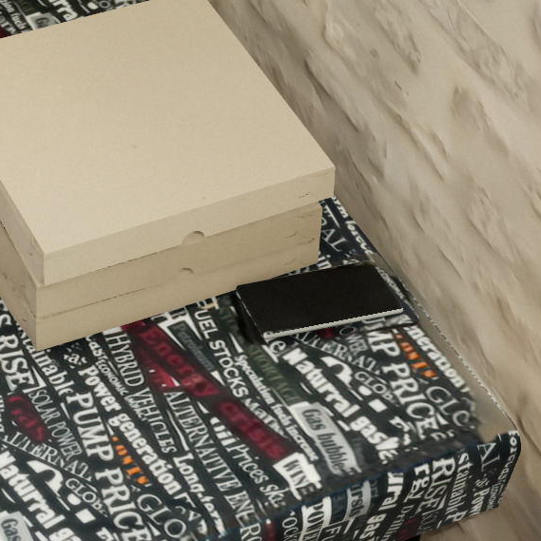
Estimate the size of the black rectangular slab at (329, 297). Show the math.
Real span ≈ 15.9 cm
Edge pixels: (249, 313), (388, 286)
Span in the image = √((388 - 249)² + (313 - 286)²) = 142 px
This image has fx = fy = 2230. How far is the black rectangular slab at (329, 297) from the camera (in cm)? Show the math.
Distance = focal length · real span / span in the image = 2230 · 15.9 / 142 = 249.7 cm
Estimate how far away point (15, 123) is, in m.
2.391
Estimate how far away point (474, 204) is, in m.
2.255
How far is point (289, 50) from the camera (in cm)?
256.0
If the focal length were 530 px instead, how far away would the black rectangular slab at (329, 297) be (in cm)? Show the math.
Distance = focal length · real span / span in the image = 530 · 15.9 / 142 = 59.3 cm
